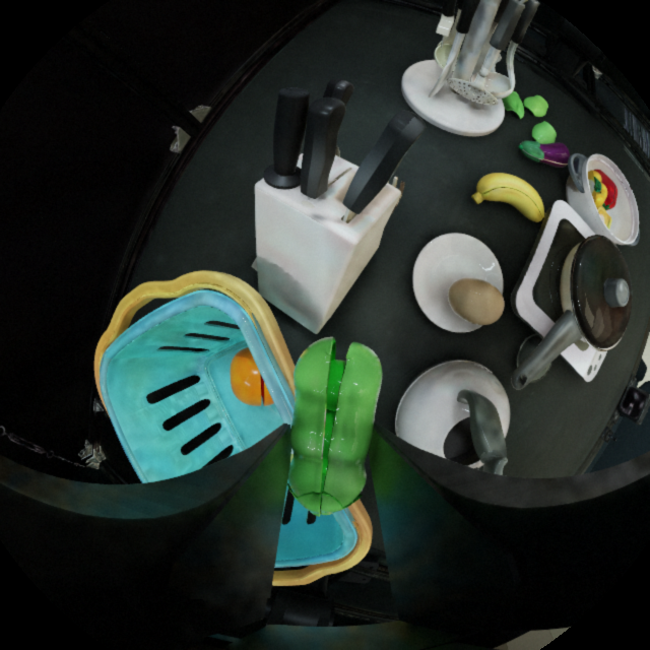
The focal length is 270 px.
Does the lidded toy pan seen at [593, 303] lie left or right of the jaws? Right
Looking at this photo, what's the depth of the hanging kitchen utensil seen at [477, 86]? 159 millimetres
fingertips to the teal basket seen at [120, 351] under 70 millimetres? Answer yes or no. No
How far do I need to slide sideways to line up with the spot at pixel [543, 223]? 238 millimetres to the right
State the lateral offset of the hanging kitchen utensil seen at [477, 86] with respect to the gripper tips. 150 millimetres to the right
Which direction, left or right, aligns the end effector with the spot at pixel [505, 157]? Right
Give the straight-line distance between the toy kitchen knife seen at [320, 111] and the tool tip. 138 millimetres
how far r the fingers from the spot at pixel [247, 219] 251 millimetres
